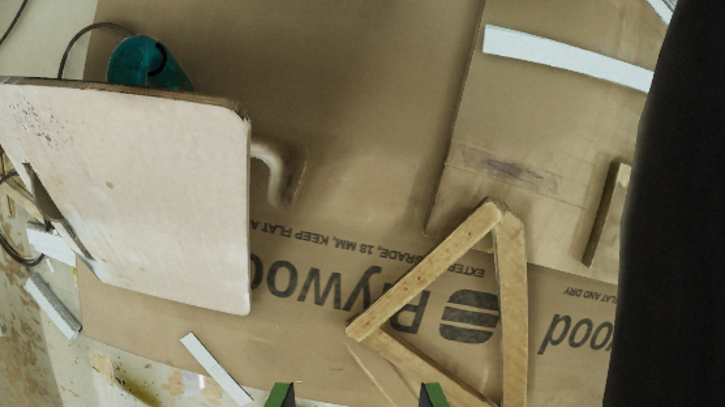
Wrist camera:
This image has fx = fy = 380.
> What side-to-side motion aligns the claw with the white strip located at x=188, y=342?
A. 235 millimeters right B. 235 millimeters left
B
> What side-to-side motion aligns the claw with the wooden triangle located at x=483, y=218?
A. 122 millimeters left B. 122 millimeters right
B
> What side-to-side motion aligns the claw with the long white strip located at x=601, y=67?
A. 274 millimeters right B. 274 millimeters left
A
> What side-to-side motion aligns the claw with pixel x=196, y=208?
A. 118 millimeters right B. 118 millimeters left
B
> What side-to-side motion aligns the claw with pixel x=545, y=165?
A. 207 millimeters right B. 207 millimeters left
A
> What side-to-side motion aligns the claw with pixel x=614, y=121?
A. 302 millimeters right B. 302 millimeters left
A
> Along the approach axis only, how far from the fingertips to the white strip located at x=188, y=342?
A. 1055 millimeters B. 557 millimeters C. 294 millimeters
C
